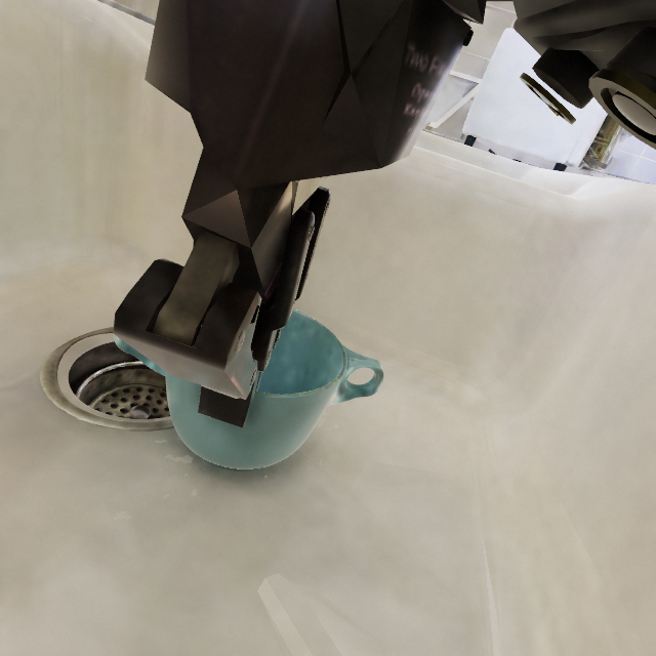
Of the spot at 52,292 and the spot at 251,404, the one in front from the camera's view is the spot at 251,404.
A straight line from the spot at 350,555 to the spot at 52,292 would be 28.3 centimetres long.
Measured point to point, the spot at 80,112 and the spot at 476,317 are 35.1 centimetres apart.
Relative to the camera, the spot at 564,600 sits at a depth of 19.0 centimetres.
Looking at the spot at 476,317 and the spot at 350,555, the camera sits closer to the spot at 350,555.
